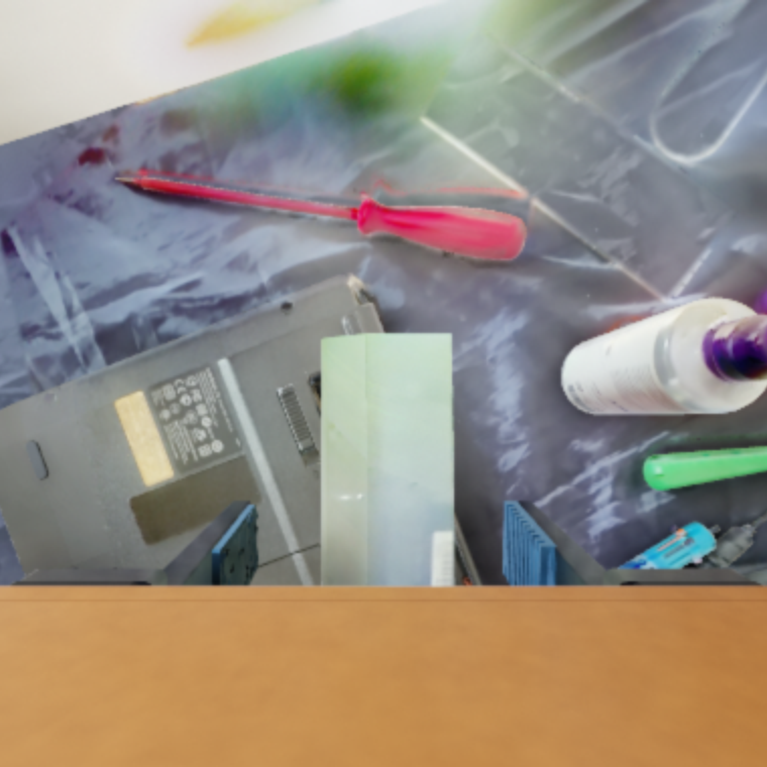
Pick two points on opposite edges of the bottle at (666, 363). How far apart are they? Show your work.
Physical size ≈ 4.5 cm
Opposite edges: (666, 313), (666, 413)
Size in the image = 413 − 313 = 100 px
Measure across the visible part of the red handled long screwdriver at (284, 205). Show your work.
Physical size ≈ 25.2 cm
Opposite edges: (127, 183), (524, 239)
Size in the image = √((524 − 127)² + (239 − 183)²) = 401 px
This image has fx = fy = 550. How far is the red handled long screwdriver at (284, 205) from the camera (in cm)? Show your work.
Distance = focal length × physical size ÷ size in the image = 550 × 25.2 ÷ 401 = 34.6 cm
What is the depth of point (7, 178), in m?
0.356
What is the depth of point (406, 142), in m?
0.355
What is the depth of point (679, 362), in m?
0.218
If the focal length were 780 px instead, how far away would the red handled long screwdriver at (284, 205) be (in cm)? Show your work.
Distance = focal length × physical size ÷ size in the image = 780 × 25.2 ÷ 401 = 49.0 cm
